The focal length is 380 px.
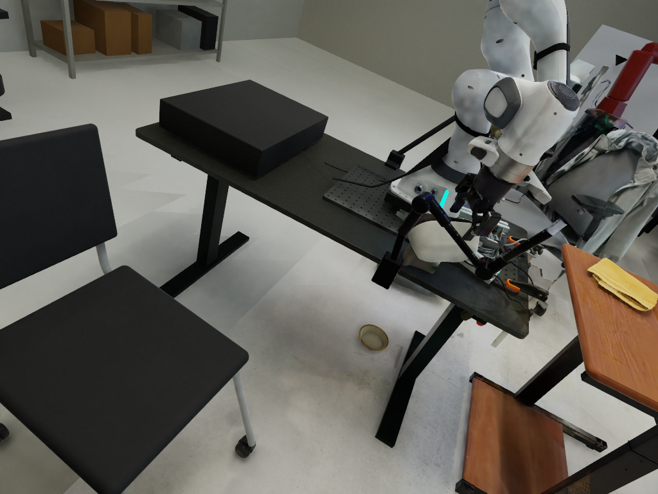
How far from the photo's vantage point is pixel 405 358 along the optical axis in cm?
164.0

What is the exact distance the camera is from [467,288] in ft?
3.297

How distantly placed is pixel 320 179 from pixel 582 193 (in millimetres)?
1335

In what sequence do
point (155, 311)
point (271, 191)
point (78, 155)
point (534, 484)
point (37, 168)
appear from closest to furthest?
point (37, 168), point (78, 155), point (155, 311), point (271, 191), point (534, 484)

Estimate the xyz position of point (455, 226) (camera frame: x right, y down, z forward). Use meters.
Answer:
(0.302, -0.050, 0.912)

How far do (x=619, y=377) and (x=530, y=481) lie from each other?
2.461 feet

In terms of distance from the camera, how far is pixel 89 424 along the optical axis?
72.7 centimetres

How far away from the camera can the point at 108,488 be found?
664 millimetres

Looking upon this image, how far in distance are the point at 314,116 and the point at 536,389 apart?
1.398m

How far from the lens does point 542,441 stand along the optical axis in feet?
4.915

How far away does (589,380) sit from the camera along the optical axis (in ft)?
2.919

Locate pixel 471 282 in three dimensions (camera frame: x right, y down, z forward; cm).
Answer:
(38.6, 9.6, 103.1)

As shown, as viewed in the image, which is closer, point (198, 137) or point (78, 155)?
point (78, 155)

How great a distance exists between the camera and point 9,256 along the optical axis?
790 millimetres

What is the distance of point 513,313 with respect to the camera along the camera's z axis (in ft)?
3.216

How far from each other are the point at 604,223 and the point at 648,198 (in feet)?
0.635

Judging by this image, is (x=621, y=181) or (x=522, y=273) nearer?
(x=522, y=273)
